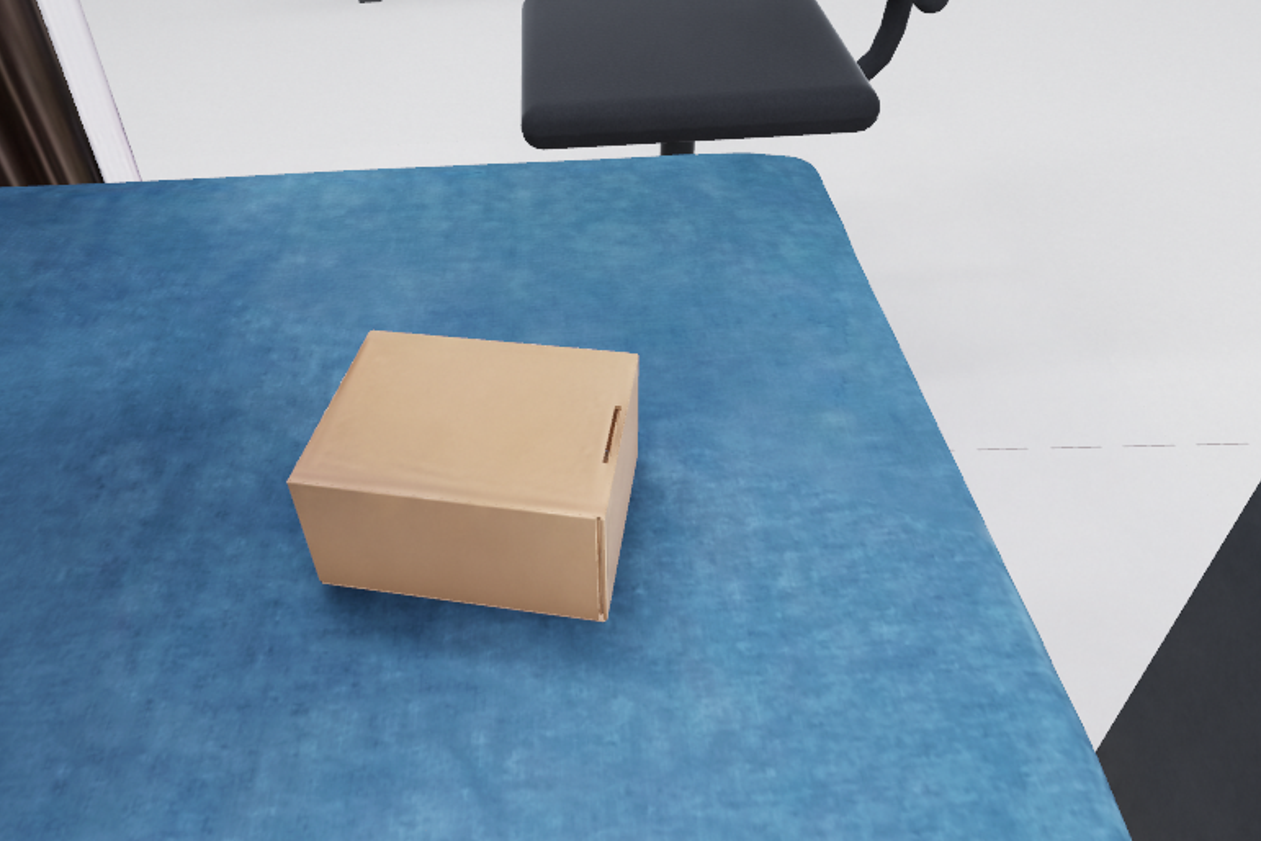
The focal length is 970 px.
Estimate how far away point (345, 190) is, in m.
0.617
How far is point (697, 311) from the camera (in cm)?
50.4
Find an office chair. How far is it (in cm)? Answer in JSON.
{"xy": [726, 44], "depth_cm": 133.7}
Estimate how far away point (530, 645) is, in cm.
35.5
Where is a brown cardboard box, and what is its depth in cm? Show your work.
Location: (427, 437)
Opposite edges: (306, 445), (631, 489)
Size in pixels = sqrt((631 - 306)^2 + (489 - 445)^2) = 328 px
Actual size: about 12.1 cm
Distance = focal length * actual size / size in pixels = 970 * 12.1 / 328 = 35.8 cm
